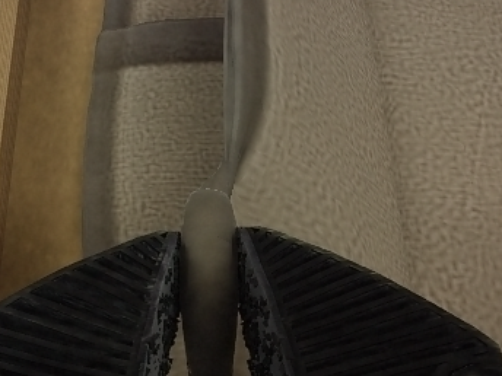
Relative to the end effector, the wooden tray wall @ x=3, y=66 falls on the left.
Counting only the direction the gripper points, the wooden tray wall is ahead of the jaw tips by 125 millimeters.
